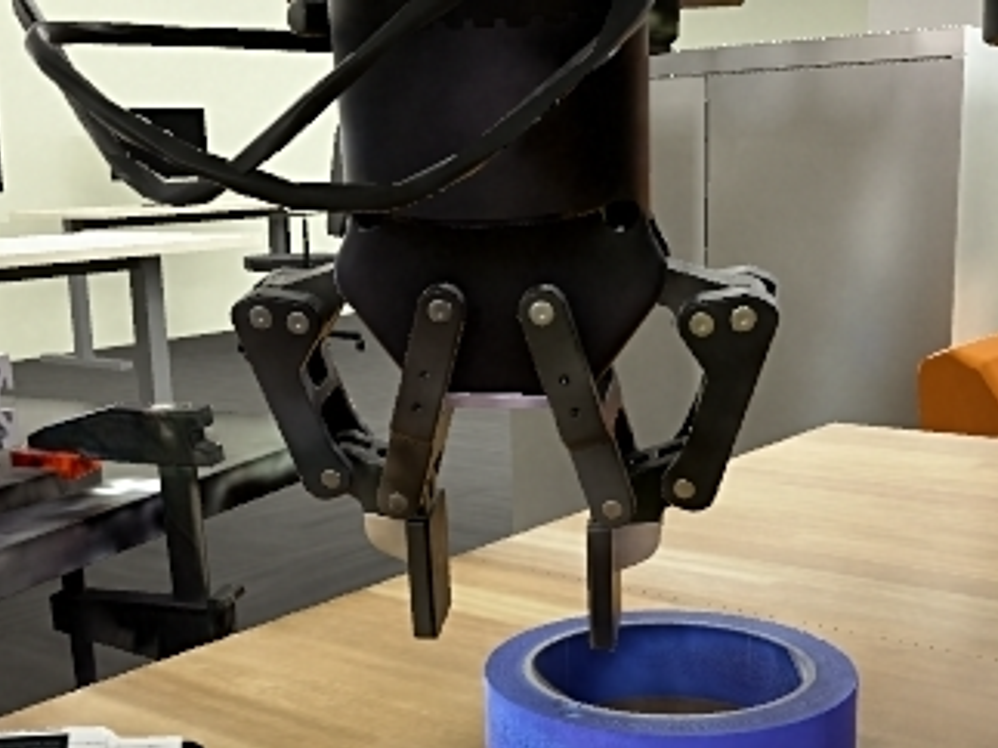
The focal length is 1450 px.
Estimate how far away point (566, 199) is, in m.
0.328
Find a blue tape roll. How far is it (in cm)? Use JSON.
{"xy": [817, 709], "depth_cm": 37.5}
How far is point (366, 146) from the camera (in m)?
0.334
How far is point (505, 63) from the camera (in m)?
0.312
